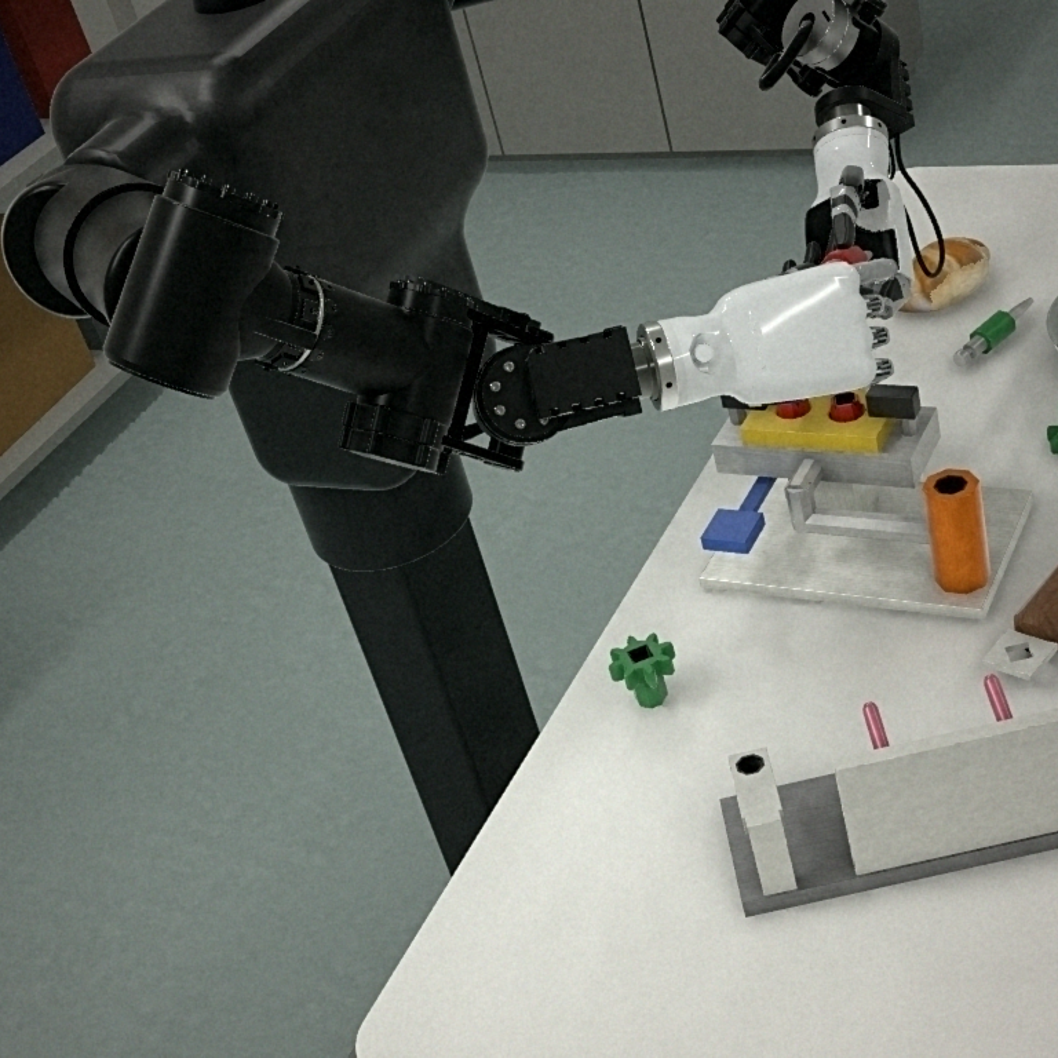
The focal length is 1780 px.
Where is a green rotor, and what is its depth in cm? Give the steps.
Position in the image: (644, 677)
Opposite edges: (609, 666), (673, 672)
Size in pixels = √((673 − 609)² + (672 − 666)²) = 64 px
Real size ≈ 4.4 cm
Depth = focal length × real size / size in pixels = 1780 × 4.4 / 64 = 122.4 cm
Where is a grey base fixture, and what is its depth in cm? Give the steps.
Position in the image: (864, 551)
Opposite edges: (755, 480), (1028, 512)
Size in pixels = √((1028 − 755)² + (512 − 480)²) = 275 px
Real size ≈ 19.9 cm
Depth = focal length × real size / size in pixels = 1780 × 19.9 / 275 = 128.8 cm
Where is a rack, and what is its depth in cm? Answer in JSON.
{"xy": [787, 850], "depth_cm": 103.8}
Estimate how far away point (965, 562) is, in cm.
122.0
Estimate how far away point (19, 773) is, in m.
2.58
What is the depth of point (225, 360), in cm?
94.3
